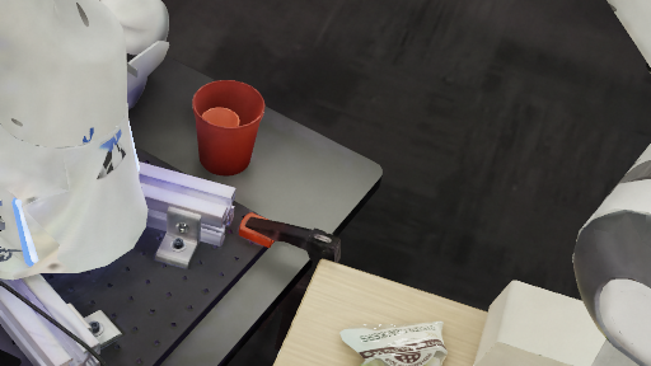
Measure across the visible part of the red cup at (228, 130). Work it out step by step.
Real size ≈ 10.3 cm
Edge pixels: (228, 80), (228, 176)
Size in pixels = 176 − 80 = 96 px
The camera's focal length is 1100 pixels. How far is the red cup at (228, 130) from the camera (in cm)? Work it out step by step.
Distance = focal length × real size / size in pixels = 1100 × 10.3 / 96 = 118.0 cm
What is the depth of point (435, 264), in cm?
207.3
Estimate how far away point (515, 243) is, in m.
2.13
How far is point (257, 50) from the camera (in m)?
2.45
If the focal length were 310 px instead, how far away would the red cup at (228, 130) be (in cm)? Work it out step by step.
Distance = focal length × real size / size in pixels = 310 × 10.3 / 96 = 33.3 cm
